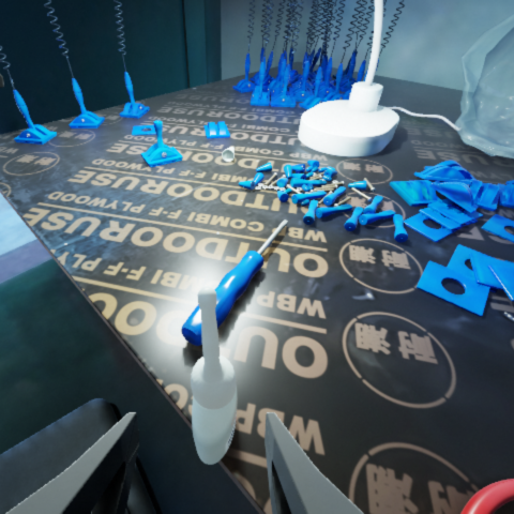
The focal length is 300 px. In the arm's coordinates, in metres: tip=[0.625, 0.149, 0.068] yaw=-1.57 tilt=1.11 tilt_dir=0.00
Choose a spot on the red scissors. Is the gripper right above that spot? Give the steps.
Red scissors: pixel (513, 487)
Where the gripper would land: (203, 435)
Offset right in the image ≈ 0.133 m
Offset up in the image ≈ -0.012 m
Image right, in the arm's axes = (cos(yaw), sin(yaw)) = (cos(-1.57), sin(-1.57)) = (0.001, -1.000)
Image up, in the arm's axes = (-sin(yaw), cos(yaw)) = (1.000, 0.001)
Move = offset right × image right + offset up × image up = 0.133 × (0.001, -1.000) + (-0.012) × (1.000, 0.001) = (-0.012, -0.133) m
Target = tip + move = (0.625, 0.149) + (-0.012, -0.133) = (0.613, 0.016) m
Length of the move = √((-0.012)² + (-0.133)²) = 0.134 m
Lined up (within 0.02 m)? 0.134 ≥ 0.02, so no
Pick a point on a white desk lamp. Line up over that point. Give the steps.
White desk lamp: pixel (349, 129)
Where the gripper would land: (203, 435)
Offset right in the image ≈ 0.168 m
Offset up in the image ≈ 0.352 m
Image right, in the arm's axes = (cos(yaw), sin(yaw)) = (cos(-1.57), sin(-1.57)) = (0.001, -1.000)
Image up, in the arm's axes = (-sin(yaw), cos(yaw)) = (1.000, 0.001)
Move = offset right × image right + offset up × image up = 0.168 × (0.001, -1.000) + 0.352 × (1.000, 0.001) = (0.352, -0.168) m
Target = tip + move = (0.625, 0.149) + (0.352, -0.168) = (0.977, -0.019) m
Length of the move = √(0.352² + (-0.168)²) = 0.390 m
Lined up before the move (within 0.02 m)? 0.390 ≥ 0.02, so no
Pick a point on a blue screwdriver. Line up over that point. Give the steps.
Blue screwdriver: pixel (224, 306)
Where the gripper would land: (203, 435)
Offset right in the image ≈ 0.008 m
Offset up in the image ≈ 0.079 m
Image right, in the arm's axes = (cos(yaw), sin(yaw)) = (cos(-1.57), sin(-1.57)) = (0.001, -1.000)
Image up, in the arm's axes = (-sin(yaw), cos(yaw)) = (1.000, 0.001)
Move = offset right × image right + offset up × image up = 0.008 × (0.001, -1.000) + 0.079 × (1.000, 0.001) = (0.079, -0.008) m
Target = tip + move = (0.625, 0.149) + (0.079, -0.008) = (0.704, 0.141) m
Length of the move = √(0.079² + (-0.008)²) = 0.079 m
Lined up before the move (within 0.02 m)? 0.079 ≥ 0.02, so no
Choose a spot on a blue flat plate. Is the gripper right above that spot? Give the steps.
Blue flat plate: pixel (428, 211)
Where the gripper would land: (203, 435)
Offset right in the image ≈ 0.204 m
Offset up in the image ≈ 0.200 m
Image right, in the arm's axes = (cos(yaw), sin(yaw)) = (cos(-1.57), sin(-1.57)) = (0.001, -1.000)
Image up, in the arm's axes = (-sin(yaw), cos(yaw)) = (1.000, 0.001)
Move = offset right × image right + offset up × image up = 0.204 × (0.001, -1.000) + 0.200 × (1.000, 0.001) = (0.200, -0.204) m
Target = tip + move = (0.625, 0.149) + (0.200, -0.204) = (0.825, -0.055) m
Length of the move = √(0.200² + (-0.204)²) = 0.286 m
Lined up (within 0.02 m)? 0.286 ≥ 0.02, so no
